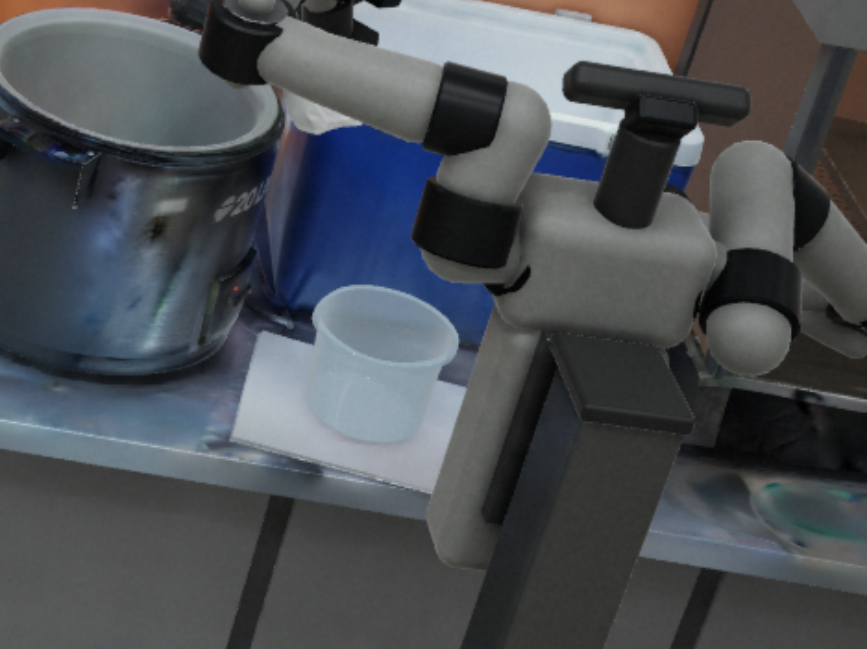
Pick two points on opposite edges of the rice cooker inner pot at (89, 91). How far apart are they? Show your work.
True size ≈ 17.3 cm
Edges: (115, 141), (147, 16)
Size in pixels = √((147 − 115)² + (141 − 16)²) = 129 px
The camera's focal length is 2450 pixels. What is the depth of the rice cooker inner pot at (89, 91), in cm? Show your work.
Distance from the camera = focal length × true size / size in pixels = 2450 × 17.3 / 129 = 328.6 cm
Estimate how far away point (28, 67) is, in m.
3.063
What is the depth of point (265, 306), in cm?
318.2
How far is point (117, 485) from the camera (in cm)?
294.7
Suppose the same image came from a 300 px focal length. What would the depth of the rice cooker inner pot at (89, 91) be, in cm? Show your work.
Distance from the camera = focal length × true size / size in pixels = 300 × 17.3 / 129 = 40.2 cm
